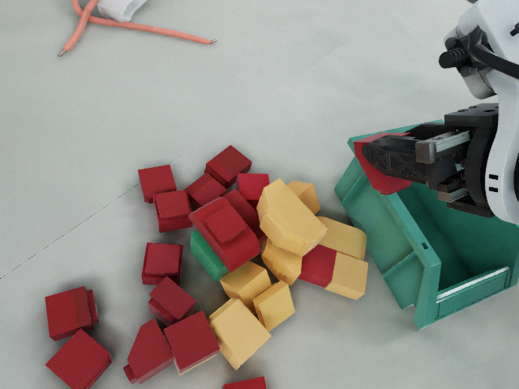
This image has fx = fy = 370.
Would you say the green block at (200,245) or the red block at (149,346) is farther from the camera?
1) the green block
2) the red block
1

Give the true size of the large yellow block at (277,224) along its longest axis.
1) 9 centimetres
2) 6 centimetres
2

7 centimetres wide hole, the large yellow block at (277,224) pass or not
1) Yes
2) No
1

